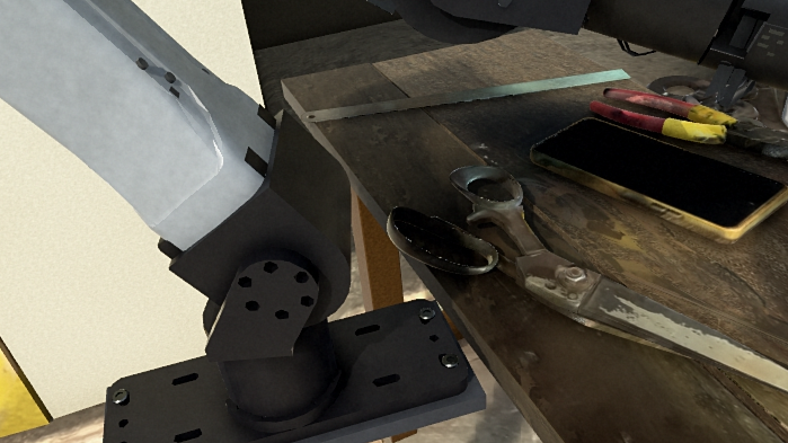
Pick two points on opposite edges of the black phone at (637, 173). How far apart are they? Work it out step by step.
Physical size ≈ 17.0 cm
Endpoints: (542, 140), (766, 218)
Apparent size = √((766 − 542)² + (218 − 140)²) = 237 px
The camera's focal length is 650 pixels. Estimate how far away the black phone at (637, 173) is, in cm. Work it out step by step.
Distance from the camera = focal length × physical size ÷ apparent size = 650 × 17.0 ÷ 237 = 46.6 cm
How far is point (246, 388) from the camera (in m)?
0.325
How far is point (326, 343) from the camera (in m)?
0.336
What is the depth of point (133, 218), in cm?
80.8
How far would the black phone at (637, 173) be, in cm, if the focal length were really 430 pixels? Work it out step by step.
Distance from the camera = focal length × physical size ÷ apparent size = 430 × 17.0 ÷ 237 = 30.8 cm
